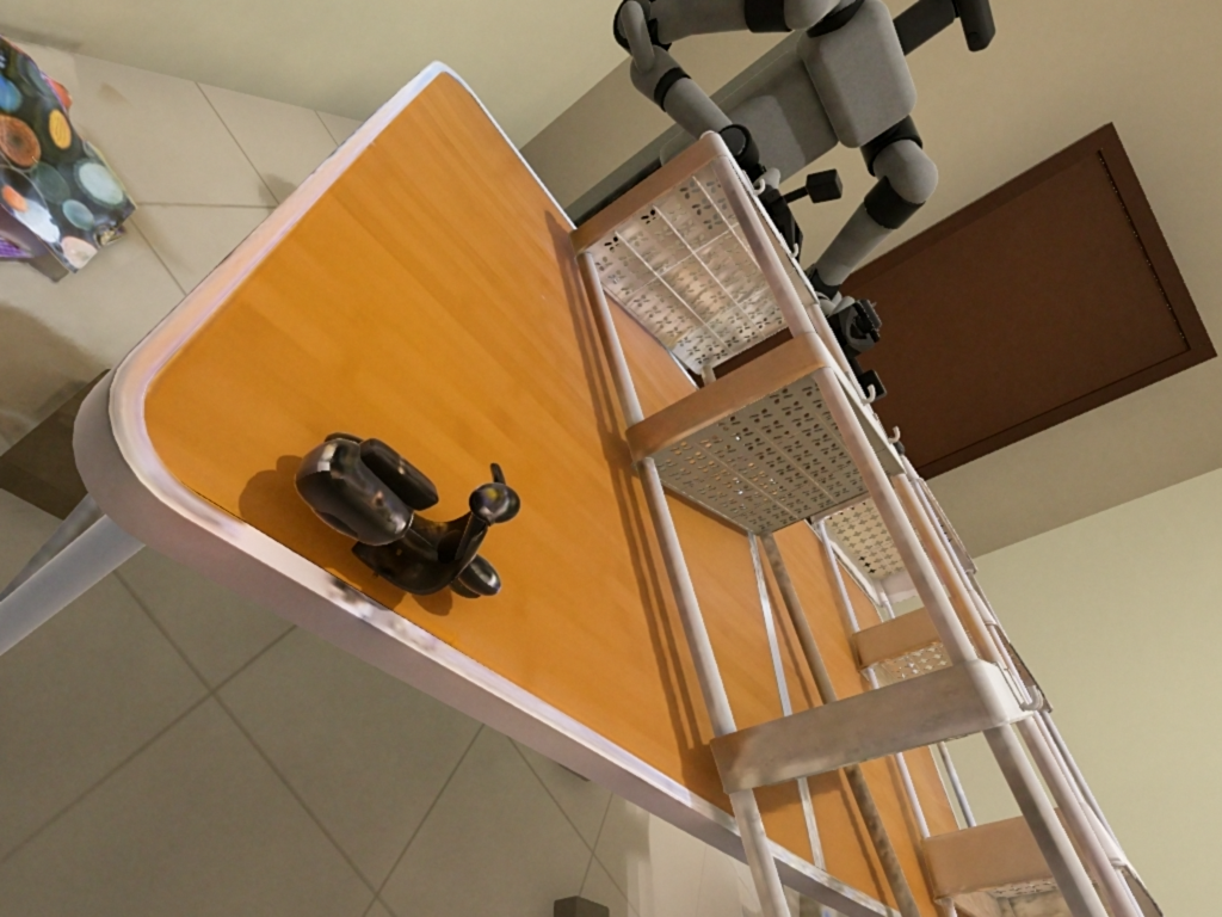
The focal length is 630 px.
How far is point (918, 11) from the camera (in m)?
1.01
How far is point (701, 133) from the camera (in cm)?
99.0
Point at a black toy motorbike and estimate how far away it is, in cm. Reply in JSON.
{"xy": [412, 552], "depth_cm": 28.7}
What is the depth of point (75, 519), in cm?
45.6
